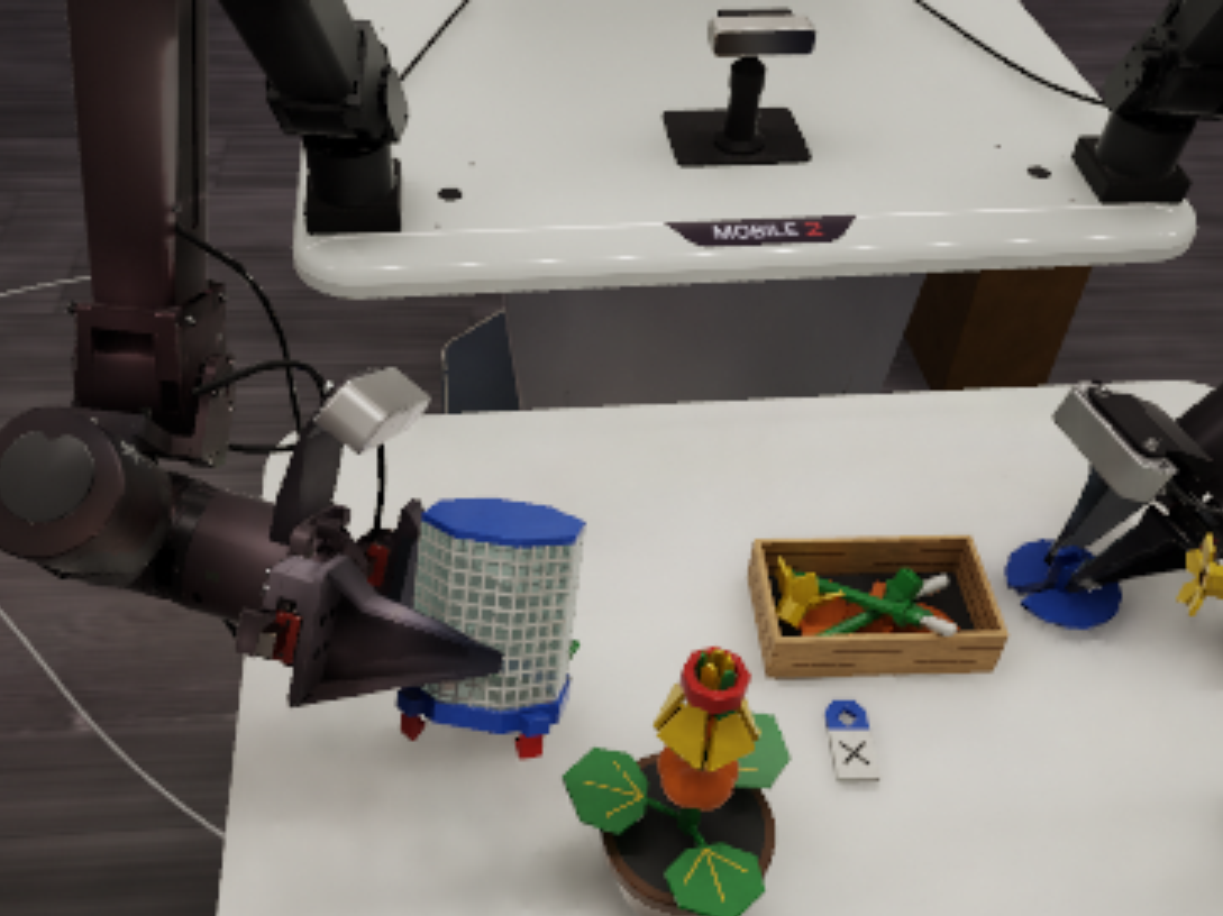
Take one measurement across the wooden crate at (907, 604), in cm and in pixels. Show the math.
Physical span ≈ 14.5 cm
Endpoints: (751, 609), (996, 602)
Span in pixels = √((996 - 751)² + (609 - 602)²) = 245 px
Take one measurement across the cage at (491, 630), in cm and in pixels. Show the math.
Physical span ≈ 10.6 cm
Endpoints: (477, 730), (511, 498)
Span in pixels = √((511 - 477)² + (730 - 498)²) = 234 px
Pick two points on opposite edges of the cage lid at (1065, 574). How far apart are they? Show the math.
Physical span ≈ 5.1 cm
Endpoints: (1050, 622), (1075, 546)
Span in pixels = √((1075 - 1050)² + (622 - 546)²) = 80 px
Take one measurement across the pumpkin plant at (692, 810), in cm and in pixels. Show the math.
Physical span ≈ 10.4 cm
Endpoints: (613, 871), (784, 741)
Span in pixels = √((784 - 613)² + (871 - 741)²) = 215 px
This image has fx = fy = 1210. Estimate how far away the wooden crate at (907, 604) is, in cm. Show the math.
Distance = focal length × physical span / span in pixels = 1210 × 14.5 / 245 = 71.6 cm
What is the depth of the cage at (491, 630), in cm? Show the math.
Distance = focal length × physical span / span in pixels = 1210 × 10.6 / 234 = 54.8 cm
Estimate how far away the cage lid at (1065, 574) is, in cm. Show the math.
Distance = focal length × physical span / span in pixels = 1210 × 5.1 / 80 = 77.1 cm
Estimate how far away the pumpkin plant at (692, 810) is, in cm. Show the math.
Distance = focal length × physical span / span in pixels = 1210 × 10.4 / 215 = 58.5 cm
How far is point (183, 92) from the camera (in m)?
0.520
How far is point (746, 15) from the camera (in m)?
0.891
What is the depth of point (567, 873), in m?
0.622
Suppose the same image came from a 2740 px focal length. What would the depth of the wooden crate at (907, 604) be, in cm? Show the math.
Distance = focal length × physical span / span in pixels = 2740 × 14.5 / 245 = 162.2 cm
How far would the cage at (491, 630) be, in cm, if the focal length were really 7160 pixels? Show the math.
Distance = focal length × physical span / span in pixels = 7160 × 10.6 / 234 = 324.3 cm
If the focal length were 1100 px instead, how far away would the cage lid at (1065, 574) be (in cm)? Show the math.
Distance = focal length × physical span / span in pixels = 1100 × 5.1 / 80 = 70.1 cm
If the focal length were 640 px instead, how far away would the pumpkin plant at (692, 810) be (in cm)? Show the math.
Distance = focal length × physical span / span in pixels = 640 × 10.4 / 215 = 31.0 cm
